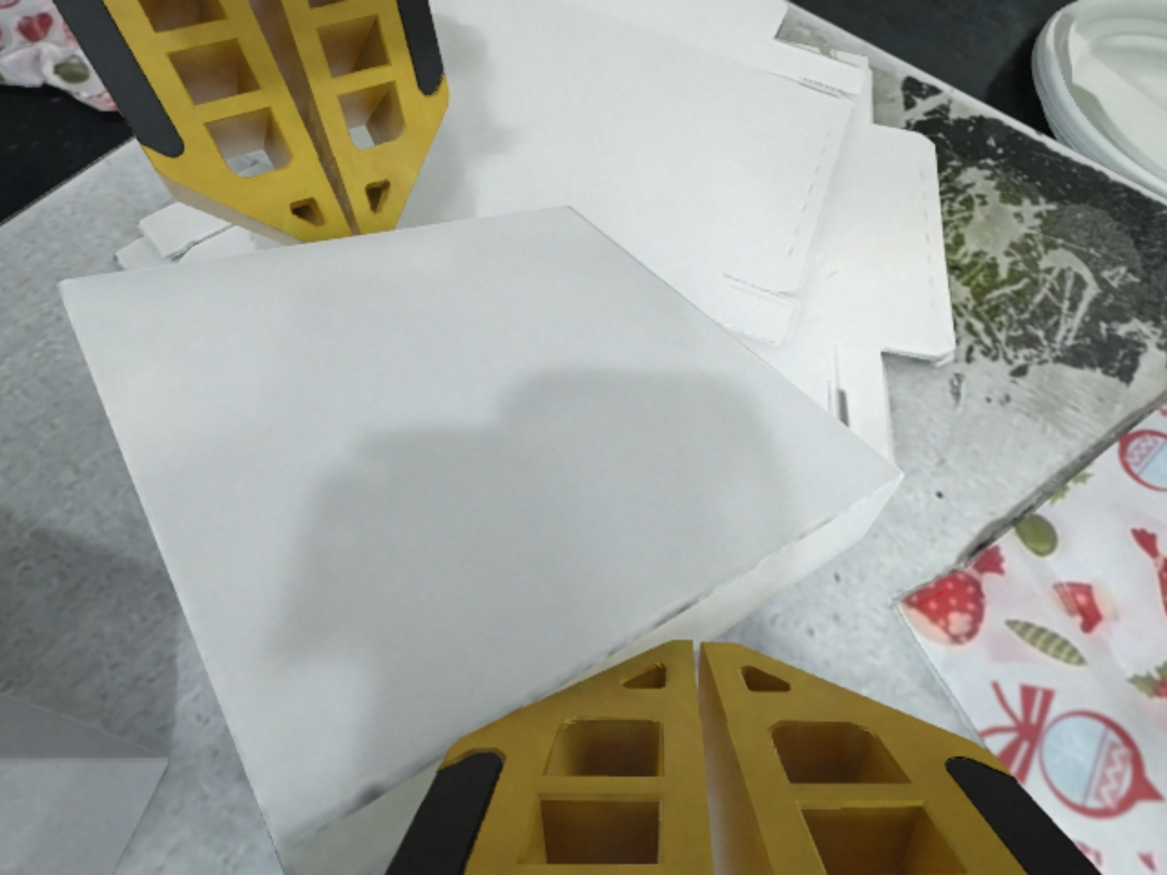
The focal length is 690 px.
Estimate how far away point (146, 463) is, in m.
0.089
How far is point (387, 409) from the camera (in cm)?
10.4
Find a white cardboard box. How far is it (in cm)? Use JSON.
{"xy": [504, 527], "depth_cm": 9.3}
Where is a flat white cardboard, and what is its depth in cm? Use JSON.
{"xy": [870, 216], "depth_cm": 23.4}
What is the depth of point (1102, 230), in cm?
25.8
